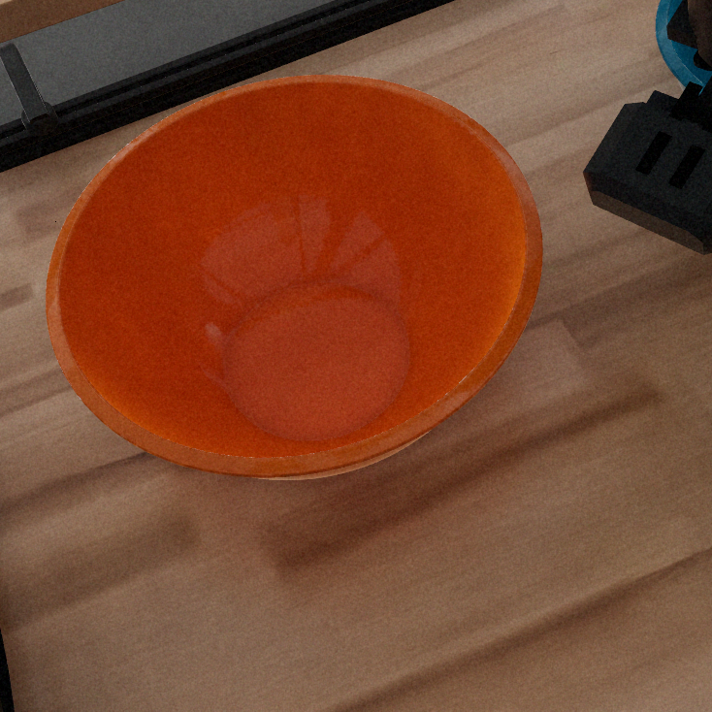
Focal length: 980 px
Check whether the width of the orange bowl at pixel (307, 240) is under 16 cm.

No

